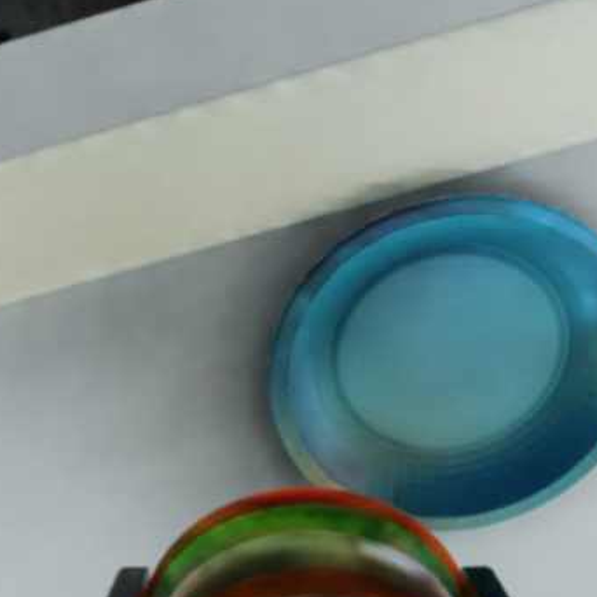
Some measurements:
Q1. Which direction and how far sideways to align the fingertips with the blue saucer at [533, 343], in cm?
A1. right: 6.4 cm

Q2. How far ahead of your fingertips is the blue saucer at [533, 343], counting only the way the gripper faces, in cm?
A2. about 2.6 cm

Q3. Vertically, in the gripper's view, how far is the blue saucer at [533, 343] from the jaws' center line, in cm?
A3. up: 5.5 cm

